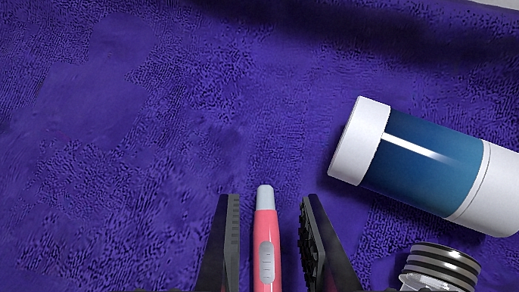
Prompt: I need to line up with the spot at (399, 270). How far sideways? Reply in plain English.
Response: Probably 2.3 inches to the right.

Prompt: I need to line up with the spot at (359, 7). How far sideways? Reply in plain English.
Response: Probably 1.7 inches to the right.

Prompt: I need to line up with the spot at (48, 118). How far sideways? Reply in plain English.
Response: Probably 4.3 inches to the left.

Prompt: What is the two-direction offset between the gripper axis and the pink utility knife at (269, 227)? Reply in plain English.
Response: 0.1 inches to the right and 0.4 inches down, roughly.

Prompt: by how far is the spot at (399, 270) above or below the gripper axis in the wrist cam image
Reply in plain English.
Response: Go 1.2 inches down.

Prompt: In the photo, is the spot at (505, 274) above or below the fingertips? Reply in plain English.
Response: The spot at (505, 274) appears below the fingertips in the photo.

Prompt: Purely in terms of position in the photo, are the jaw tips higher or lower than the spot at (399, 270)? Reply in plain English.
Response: The jaw tips are higher in the photo.

